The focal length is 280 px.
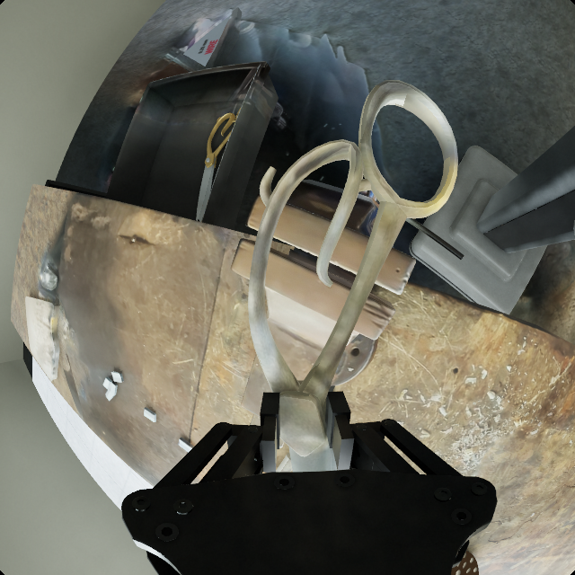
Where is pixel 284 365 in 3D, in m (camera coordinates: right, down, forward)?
(-0.001, 0.032, 0.112)

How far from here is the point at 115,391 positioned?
0.455m

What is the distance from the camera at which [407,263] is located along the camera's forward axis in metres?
0.151

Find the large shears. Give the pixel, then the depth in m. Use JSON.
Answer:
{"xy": [209, 170], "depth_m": 0.518}

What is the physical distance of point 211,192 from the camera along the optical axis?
16.51 inches

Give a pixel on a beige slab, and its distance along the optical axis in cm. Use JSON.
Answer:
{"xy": [47, 345], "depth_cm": 54.8}

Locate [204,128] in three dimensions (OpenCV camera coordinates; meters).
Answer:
(-0.187, -0.357, 0.536)

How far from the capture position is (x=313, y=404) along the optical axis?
4.10 inches

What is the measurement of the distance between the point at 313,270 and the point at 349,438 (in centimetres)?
10.9

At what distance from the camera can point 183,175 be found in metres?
0.558

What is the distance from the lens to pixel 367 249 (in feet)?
0.318

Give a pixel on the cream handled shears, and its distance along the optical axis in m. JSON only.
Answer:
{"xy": [305, 408], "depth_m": 0.105}

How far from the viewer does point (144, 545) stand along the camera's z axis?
1.31 inches

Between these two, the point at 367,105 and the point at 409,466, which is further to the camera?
the point at 367,105

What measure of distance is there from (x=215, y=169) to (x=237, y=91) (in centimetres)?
18.3

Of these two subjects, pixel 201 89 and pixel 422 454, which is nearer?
pixel 422 454

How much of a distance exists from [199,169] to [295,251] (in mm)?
424

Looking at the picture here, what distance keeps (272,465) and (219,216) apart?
1.450ft

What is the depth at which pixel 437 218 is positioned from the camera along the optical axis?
902 mm

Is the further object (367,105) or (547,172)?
(547,172)
